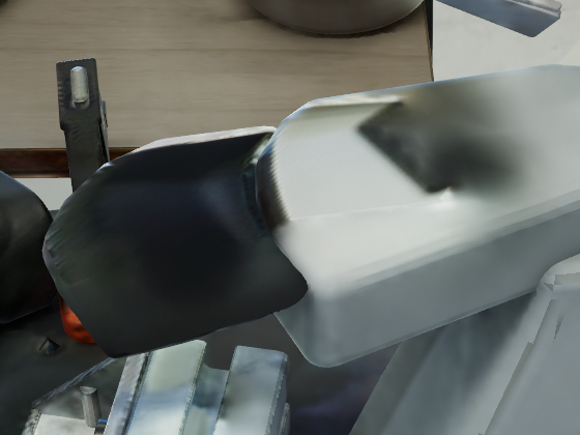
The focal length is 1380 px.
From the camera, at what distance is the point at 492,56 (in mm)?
1686

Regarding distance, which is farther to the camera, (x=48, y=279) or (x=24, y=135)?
(x=24, y=135)

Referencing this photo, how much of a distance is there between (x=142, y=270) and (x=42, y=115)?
271mm

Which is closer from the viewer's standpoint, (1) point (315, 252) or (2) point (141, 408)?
(1) point (315, 252)

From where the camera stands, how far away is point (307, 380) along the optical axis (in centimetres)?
45.1

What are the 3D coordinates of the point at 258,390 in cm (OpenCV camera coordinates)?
(-0.9, 4.8, 38.2)

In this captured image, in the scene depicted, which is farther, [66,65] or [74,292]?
[66,65]

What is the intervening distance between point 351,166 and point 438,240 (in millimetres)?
28

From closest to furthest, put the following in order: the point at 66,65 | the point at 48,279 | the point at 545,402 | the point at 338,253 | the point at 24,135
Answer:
the point at 338,253 < the point at 545,402 < the point at 48,279 < the point at 66,65 < the point at 24,135

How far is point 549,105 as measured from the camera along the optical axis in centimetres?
32.0

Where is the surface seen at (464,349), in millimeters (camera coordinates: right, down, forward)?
(44, 33, 347)

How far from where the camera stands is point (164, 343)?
0.277 metres

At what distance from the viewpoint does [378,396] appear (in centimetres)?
38.5

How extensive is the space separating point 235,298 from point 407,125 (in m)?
0.062

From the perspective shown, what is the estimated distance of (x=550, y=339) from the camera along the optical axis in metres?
0.323

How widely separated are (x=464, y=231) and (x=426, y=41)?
0.299m

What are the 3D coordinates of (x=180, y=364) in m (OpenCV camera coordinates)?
(-0.031, 0.041, 0.389)

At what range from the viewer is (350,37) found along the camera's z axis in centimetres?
58.3

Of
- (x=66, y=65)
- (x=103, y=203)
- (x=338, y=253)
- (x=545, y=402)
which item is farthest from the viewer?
(x=66, y=65)

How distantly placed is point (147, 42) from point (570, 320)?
30.5cm

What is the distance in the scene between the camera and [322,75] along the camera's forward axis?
56.6 cm

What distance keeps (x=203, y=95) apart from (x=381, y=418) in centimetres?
21.4

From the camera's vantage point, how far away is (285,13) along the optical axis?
0.579m
